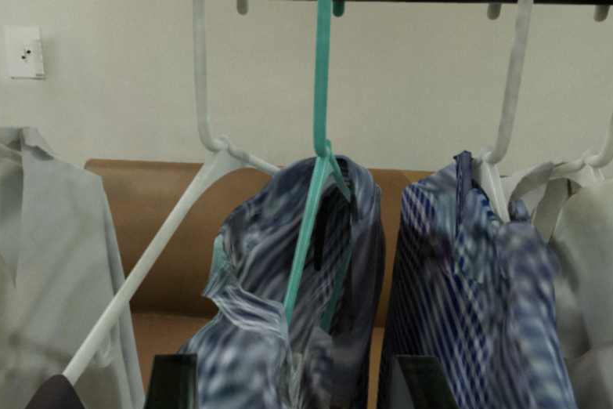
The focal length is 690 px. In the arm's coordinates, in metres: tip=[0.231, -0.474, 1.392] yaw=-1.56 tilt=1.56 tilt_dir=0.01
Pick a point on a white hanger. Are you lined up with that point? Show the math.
White hanger: at (228, 153)
Where the gripper would land if it went straight down: below the image
Gap right in the image ≈ -0.016 m
Gap up in the image ≈ 0.272 m
Image right, in the arm's axes = (cos(yaw), sin(yaw)) = (cos(-1.56), sin(-1.56)) = (0.011, -1.000)
Image up, in the arm's axes = (-sin(yaw), cos(yaw)) = (1.000, 0.011)
Move = gap right × image right + gap up × image up = -0.016 × (0.011, -1.000) + 0.272 × (1.000, 0.011) = (0.272, 0.019) m
New position = tip + move = (0.231, -0.474) + (0.272, 0.019) = (0.503, -0.455) m
Length of the move = √(0.272² + 0.019²) = 0.273 m
Lined up (within 0.02 m)? 0.273 ≥ 0.02, so no
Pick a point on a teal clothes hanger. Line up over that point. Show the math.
Teal clothes hanger: at (322, 165)
Where the gripper would land if it went straight down: below the image
Gap right in the image ≈ 0.035 m
Gap up in the image ≈ 0.247 m
Image right, in the arm's axes = (cos(yaw), sin(yaw)) = (cos(-1.56), sin(-1.56)) = (0.011, -1.000)
Image up, in the arm's axes = (-sin(yaw), cos(yaw)) = (1.000, 0.011)
Move = gap right × image right + gap up × image up = 0.035 × (0.011, -1.000) + 0.247 × (1.000, 0.011) = (0.247, -0.032) m
New position = tip + move = (0.231, -0.474) + (0.247, -0.032) = (0.478, -0.506) m
Length of the move = √(0.247² + (-0.032)²) = 0.249 m
Lined up before the move (within 0.02 m)? 0.249 ≥ 0.02, so no
